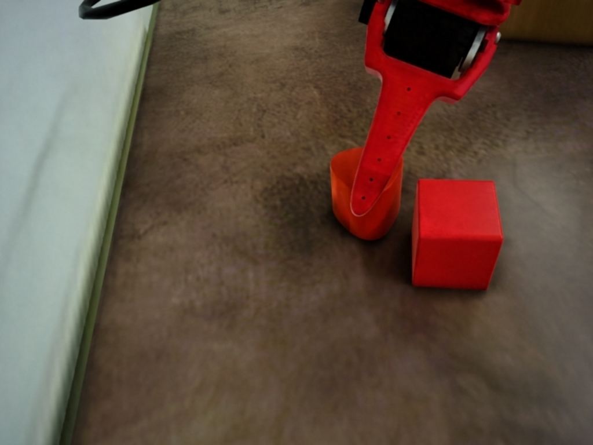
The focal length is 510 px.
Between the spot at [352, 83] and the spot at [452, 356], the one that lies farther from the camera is the spot at [352, 83].
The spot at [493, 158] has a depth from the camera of 30.7 centimeters.
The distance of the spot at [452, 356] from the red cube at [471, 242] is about 5.1 centimeters.
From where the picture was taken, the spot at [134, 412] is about 22.2 centimeters away.
